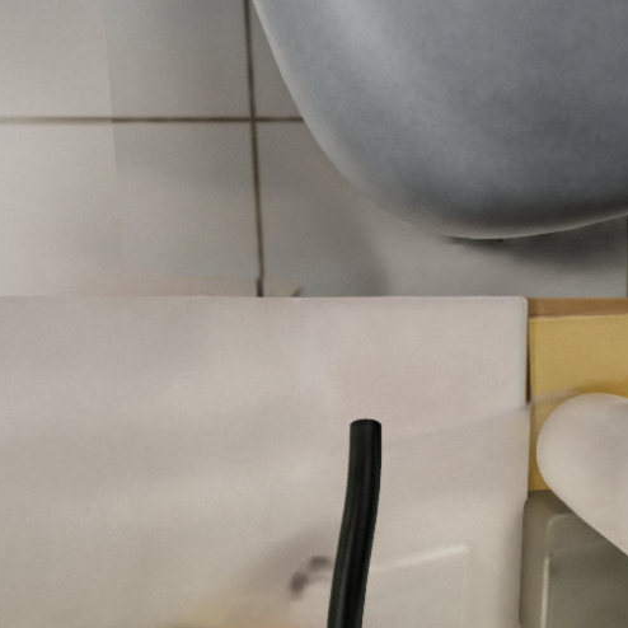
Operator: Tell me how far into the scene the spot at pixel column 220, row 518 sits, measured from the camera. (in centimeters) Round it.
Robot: Maybe 31 cm.
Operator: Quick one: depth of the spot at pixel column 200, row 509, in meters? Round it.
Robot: 0.31 m or so.
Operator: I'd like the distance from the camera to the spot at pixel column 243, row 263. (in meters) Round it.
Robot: About 0.61 m.
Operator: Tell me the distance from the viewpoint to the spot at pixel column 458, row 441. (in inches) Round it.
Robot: It's 12 in away.
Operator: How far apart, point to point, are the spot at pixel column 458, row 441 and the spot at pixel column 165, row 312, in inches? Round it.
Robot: Approximately 7 in.
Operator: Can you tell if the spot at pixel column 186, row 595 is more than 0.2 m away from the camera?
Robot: yes
